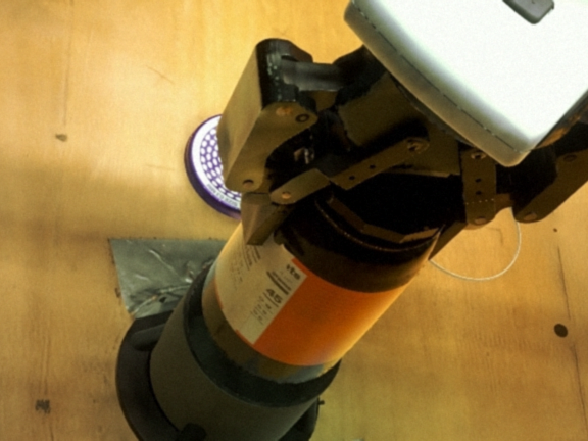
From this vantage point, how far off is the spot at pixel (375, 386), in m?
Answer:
0.710
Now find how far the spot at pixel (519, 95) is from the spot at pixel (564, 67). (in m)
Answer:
0.016
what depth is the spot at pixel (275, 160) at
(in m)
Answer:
0.501
